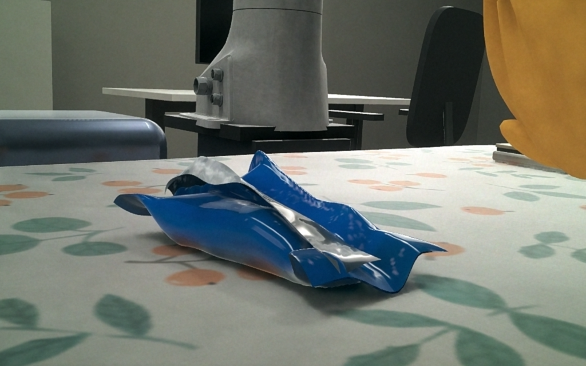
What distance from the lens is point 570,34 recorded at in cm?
8.1

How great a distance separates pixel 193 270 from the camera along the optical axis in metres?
0.22

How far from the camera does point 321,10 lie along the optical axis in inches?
30.24

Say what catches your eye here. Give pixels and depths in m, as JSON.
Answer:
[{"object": "blue snack packet", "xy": [273, 212], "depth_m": 0.214}]

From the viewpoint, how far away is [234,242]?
0.22m

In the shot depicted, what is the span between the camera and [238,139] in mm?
711

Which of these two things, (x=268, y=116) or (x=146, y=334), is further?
(x=268, y=116)

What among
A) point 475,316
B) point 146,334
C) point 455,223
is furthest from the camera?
point 455,223

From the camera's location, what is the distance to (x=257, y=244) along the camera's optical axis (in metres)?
0.21

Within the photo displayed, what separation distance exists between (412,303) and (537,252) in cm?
9.5

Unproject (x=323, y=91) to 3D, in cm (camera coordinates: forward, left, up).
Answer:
(79.0, -3.8, 11.5)

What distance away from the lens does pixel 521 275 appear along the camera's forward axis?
231 mm

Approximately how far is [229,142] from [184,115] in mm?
117

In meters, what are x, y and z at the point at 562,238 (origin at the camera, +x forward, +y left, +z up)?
(0.293, -0.124, -0.026)

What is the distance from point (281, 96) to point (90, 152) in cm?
22.6

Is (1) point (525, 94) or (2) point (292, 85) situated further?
(2) point (292, 85)

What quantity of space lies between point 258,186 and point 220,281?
0.05 meters

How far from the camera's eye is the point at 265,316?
18.1 cm
